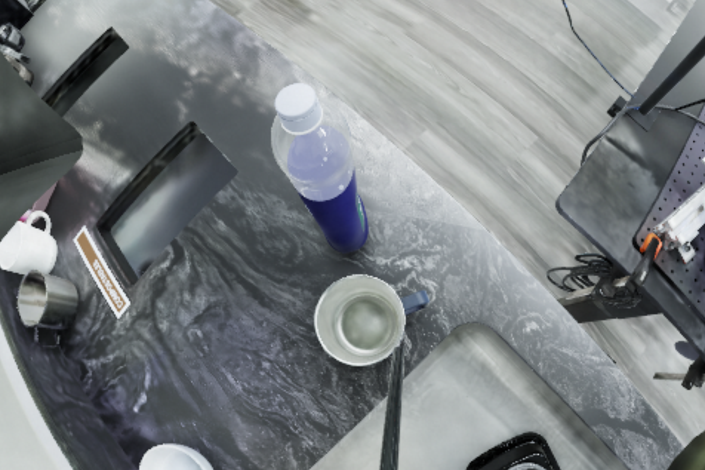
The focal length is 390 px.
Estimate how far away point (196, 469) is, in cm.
44.0
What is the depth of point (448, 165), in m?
1.441
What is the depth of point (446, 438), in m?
0.599
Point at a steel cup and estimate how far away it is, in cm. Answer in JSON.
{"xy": [33, 303], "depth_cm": 43.2}
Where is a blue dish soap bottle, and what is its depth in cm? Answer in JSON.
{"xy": [333, 208], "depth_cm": 33.4}
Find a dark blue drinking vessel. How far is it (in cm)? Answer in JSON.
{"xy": [354, 325], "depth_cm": 45.8}
